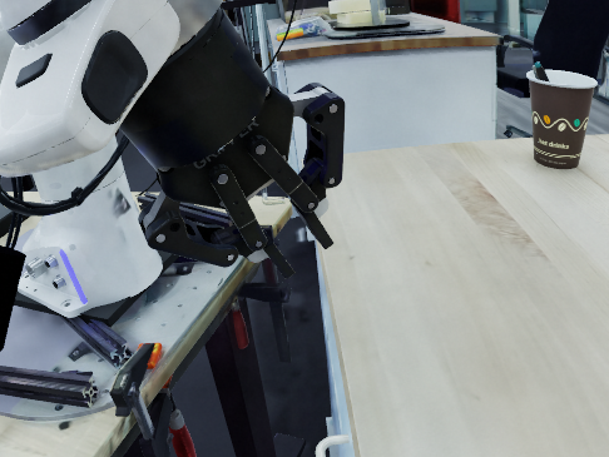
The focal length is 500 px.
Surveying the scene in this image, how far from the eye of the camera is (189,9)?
0.179m

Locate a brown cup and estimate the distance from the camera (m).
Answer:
(564,134), 0.536 m

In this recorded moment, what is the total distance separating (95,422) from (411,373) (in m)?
0.335

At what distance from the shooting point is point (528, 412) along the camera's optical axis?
0.262 meters

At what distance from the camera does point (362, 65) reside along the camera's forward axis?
5.542ft

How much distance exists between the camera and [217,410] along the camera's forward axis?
55.39 inches

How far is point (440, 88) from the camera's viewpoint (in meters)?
1.741

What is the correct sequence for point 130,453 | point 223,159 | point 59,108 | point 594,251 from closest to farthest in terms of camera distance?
1. point 59,108
2. point 223,159
3. point 594,251
4. point 130,453

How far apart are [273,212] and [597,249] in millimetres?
537

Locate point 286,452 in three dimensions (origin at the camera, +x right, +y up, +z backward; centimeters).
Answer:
(-3.7, -54.5, -113.9)

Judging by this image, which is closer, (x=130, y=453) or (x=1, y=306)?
(x=1, y=306)

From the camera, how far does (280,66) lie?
5.500ft

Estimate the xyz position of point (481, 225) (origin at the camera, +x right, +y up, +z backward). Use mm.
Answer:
(169, 5, -459)

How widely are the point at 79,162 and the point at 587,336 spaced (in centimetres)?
50.9

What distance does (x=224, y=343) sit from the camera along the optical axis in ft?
2.566

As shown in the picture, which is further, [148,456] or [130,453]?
[130,453]

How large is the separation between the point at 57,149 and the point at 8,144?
0.024 meters

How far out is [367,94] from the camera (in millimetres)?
1740
